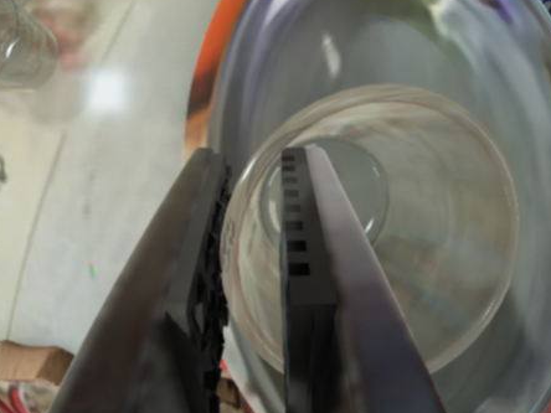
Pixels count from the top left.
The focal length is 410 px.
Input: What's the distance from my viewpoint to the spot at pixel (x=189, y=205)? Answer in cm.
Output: approx. 5.0 centimetres
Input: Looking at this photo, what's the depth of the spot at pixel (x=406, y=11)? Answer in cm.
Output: approx. 19.8 centimetres
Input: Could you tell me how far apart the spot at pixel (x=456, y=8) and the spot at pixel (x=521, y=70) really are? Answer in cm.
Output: approx. 5.3 centimetres
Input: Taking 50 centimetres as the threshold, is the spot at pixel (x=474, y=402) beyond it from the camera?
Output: nope
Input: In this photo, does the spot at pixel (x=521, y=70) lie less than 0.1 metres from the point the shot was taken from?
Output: nope
